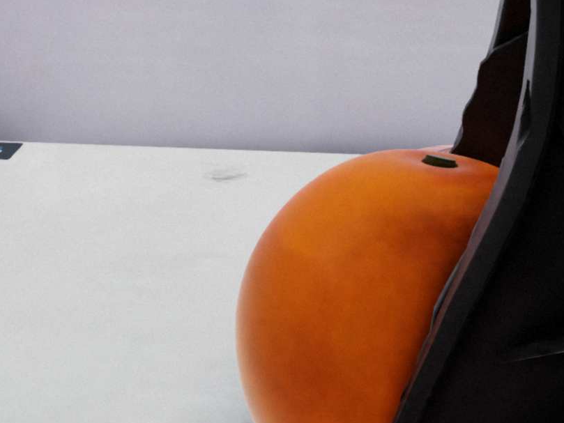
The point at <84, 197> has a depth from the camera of 73.4 centimeters.
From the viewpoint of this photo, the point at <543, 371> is 18.9 centimeters away.
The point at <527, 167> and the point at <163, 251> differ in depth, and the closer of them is the point at <527, 167>.
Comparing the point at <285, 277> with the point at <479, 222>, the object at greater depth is the point at <285, 277>.
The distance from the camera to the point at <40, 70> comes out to 84.1 centimeters.
